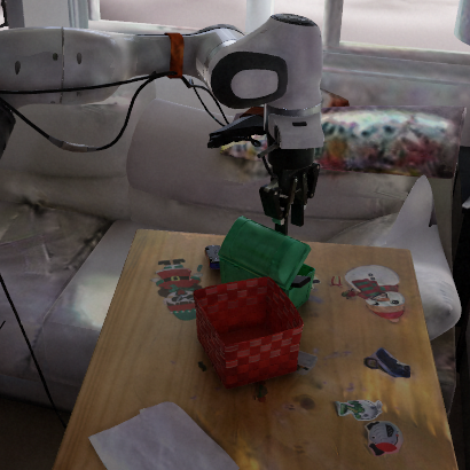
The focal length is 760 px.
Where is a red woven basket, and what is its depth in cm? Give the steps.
Pixel: (256, 350)
Edge pixels: (237, 280), (263, 380)
Apparent size = sqrt((263 - 237)**2 + (380 - 280)**2) = 103 px
Physical size ~ 15.0 cm
Distance from the camera = focal length * physical size / apparent size = 760 * 15.0 / 103 = 110.7 cm
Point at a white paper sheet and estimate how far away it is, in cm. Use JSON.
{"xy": [162, 452], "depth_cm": 97.2}
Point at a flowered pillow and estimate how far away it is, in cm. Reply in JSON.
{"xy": [357, 140], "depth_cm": 228.0}
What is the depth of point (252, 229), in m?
1.202
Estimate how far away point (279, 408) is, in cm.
103.9
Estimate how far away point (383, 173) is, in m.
2.277
